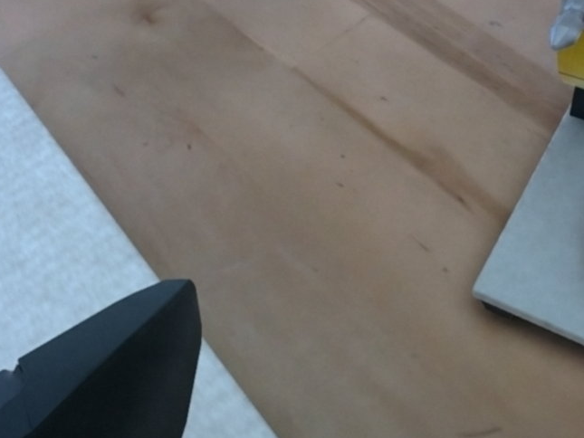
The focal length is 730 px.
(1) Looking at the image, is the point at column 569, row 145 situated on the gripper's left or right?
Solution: Right!
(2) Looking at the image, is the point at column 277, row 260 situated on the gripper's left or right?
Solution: Left!
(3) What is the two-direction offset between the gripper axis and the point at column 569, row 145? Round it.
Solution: Go 6 centimeters to the right and 2 centimeters down.
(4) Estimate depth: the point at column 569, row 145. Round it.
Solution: 25 centimeters from the camera.
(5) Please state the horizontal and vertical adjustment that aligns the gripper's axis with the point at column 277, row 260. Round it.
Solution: To line the gripper up with the point at column 277, row 260 in its own frame, it should move 4 centimeters to the left and 6 centimeters down.
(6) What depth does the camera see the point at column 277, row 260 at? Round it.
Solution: Roughly 26 centimeters from the viewpoint.
